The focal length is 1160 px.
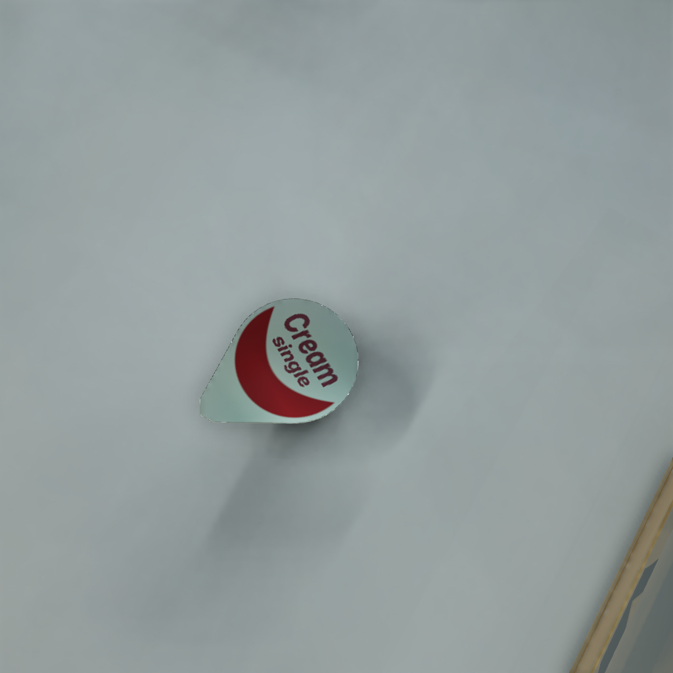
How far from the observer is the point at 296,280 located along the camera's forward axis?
0.347m

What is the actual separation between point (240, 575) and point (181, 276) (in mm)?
89

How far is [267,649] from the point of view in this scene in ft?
1.041

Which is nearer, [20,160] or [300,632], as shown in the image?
[300,632]

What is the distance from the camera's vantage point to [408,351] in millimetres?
343

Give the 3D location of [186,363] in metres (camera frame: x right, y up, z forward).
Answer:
(-0.044, -0.008, 0.338)

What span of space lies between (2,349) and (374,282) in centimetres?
11.1

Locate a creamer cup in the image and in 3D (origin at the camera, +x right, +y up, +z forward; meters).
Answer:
[314, 353], at (-0.006, -0.005, 0.312)

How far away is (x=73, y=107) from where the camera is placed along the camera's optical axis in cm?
35.8

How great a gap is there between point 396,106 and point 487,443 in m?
0.110

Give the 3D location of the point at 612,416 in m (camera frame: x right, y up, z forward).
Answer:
(0.081, -0.023, 0.341)

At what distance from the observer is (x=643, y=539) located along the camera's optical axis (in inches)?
12.55

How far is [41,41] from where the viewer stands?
0.364 meters

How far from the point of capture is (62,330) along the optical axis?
1.111 ft

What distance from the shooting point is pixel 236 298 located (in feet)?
1.130

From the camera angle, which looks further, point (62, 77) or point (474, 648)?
point (62, 77)
